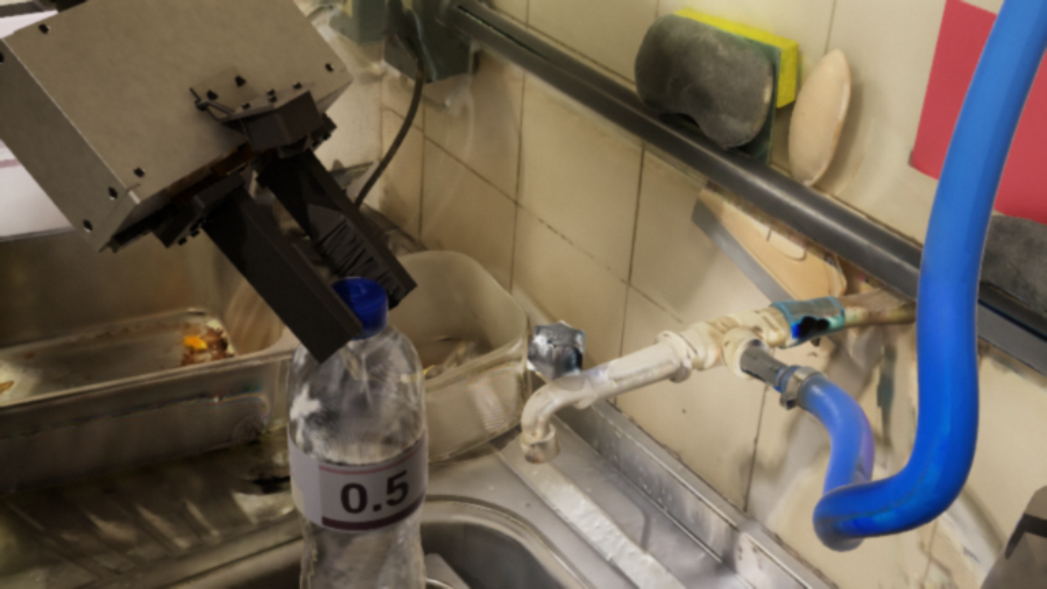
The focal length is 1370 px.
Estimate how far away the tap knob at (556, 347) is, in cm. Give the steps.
Physical size ≈ 3.3 cm
Endpoints: (552, 380), (561, 320)
Size in pixels = √((561 - 552)² + (380 - 320)²) = 61 px
Depth = focal length · physical size / size in pixels = 1370 · 3.3 / 61 = 74.1 cm
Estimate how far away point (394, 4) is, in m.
1.094
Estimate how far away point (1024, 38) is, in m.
0.483
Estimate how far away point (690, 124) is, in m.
0.892
